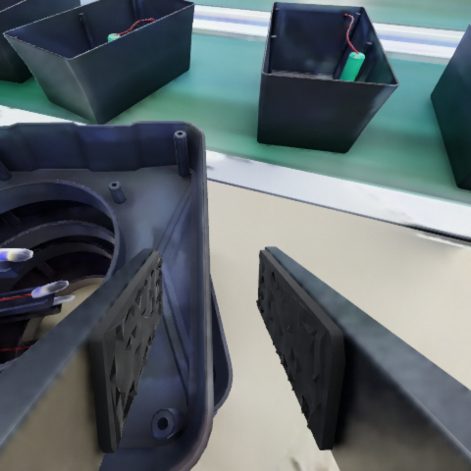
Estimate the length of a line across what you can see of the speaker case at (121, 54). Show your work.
Real span ≈ 27.6 cm
Edge pixels: (38, 83), (192, 31)
Apparent span = √((192 - 38)² + (83 - 31)²) = 163 px
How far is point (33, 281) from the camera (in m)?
0.247
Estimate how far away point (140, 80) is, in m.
0.428
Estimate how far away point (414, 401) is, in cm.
2.6
